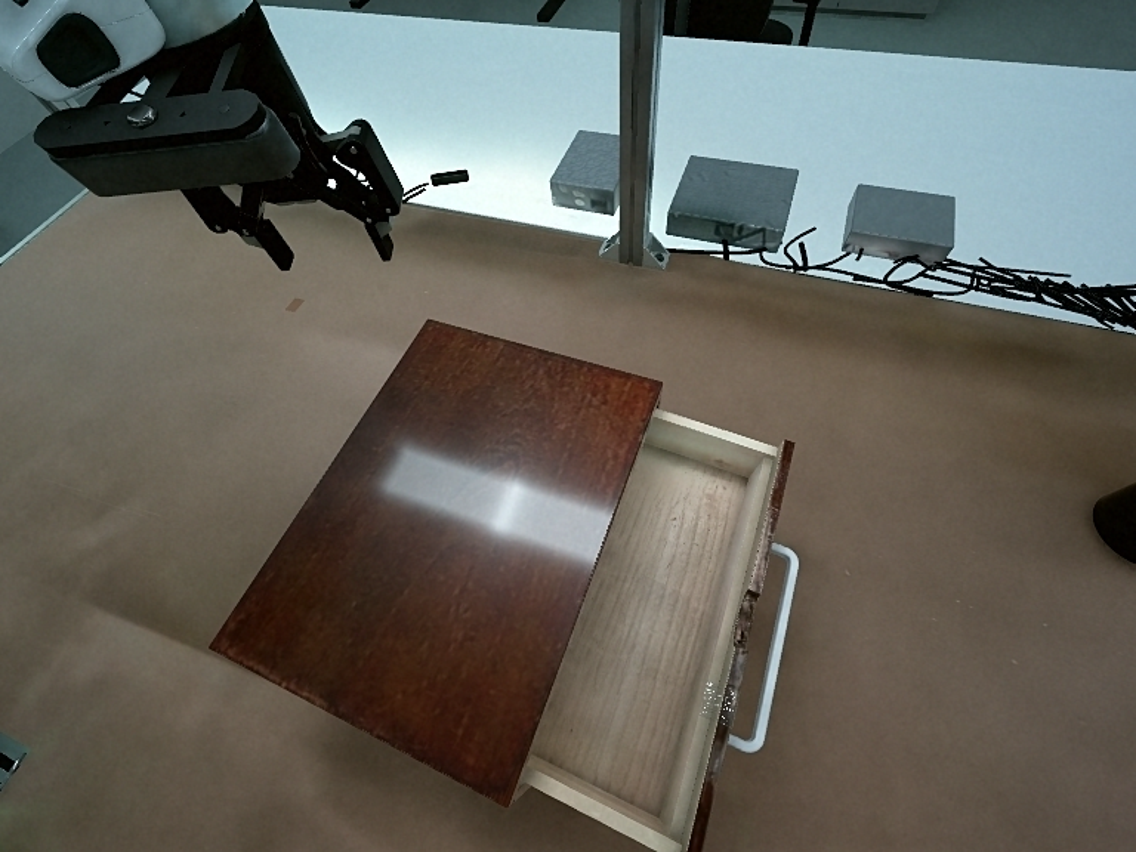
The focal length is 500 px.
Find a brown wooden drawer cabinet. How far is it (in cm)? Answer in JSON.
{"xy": [549, 642], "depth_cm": 36.1}
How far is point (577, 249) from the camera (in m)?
0.859
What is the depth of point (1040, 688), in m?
0.495
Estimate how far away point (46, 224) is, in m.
1.044
